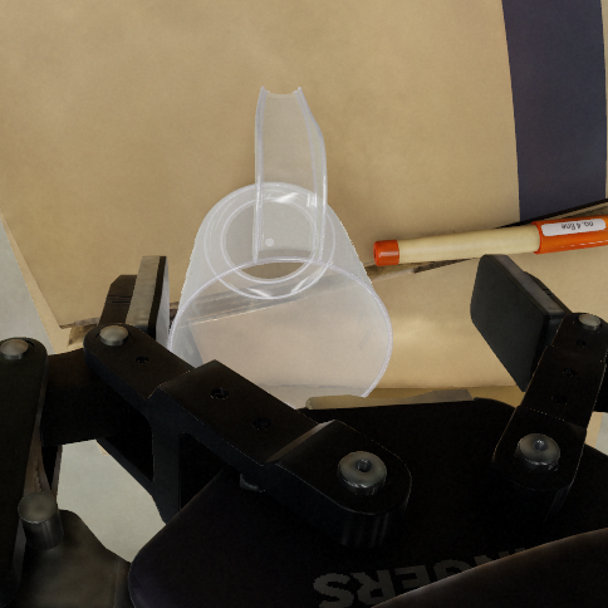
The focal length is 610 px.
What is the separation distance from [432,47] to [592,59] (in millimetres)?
83

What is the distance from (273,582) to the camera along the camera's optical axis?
7.1cm

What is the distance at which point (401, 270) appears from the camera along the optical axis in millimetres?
309

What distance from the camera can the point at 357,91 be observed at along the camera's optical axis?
0.25 meters

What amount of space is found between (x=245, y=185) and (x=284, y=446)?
203 mm

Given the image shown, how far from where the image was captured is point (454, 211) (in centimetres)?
29.2

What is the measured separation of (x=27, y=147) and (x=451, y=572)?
0.815 feet

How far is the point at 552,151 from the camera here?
0.911 ft

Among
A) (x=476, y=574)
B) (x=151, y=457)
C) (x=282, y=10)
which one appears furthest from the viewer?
(x=282, y=10)

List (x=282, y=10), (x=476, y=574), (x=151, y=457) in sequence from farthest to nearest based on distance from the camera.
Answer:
(x=282, y=10) → (x=151, y=457) → (x=476, y=574)

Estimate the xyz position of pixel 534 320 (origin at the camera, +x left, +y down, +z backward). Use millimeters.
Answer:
(-54, 5, -138)

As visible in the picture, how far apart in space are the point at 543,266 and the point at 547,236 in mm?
32

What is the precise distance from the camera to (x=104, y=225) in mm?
275

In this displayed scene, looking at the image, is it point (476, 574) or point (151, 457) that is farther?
point (151, 457)

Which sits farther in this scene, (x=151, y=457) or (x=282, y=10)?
(x=282, y=10)

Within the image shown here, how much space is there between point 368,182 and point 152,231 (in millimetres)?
104

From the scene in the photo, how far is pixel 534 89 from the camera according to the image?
25.8 cm

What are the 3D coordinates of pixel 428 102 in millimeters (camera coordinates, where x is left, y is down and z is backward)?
(-57, -88, -257)

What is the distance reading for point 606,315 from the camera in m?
0.34

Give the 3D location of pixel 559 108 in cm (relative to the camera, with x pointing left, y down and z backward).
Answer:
(-12.4, -8.8, -26.5)

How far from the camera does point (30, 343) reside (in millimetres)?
107
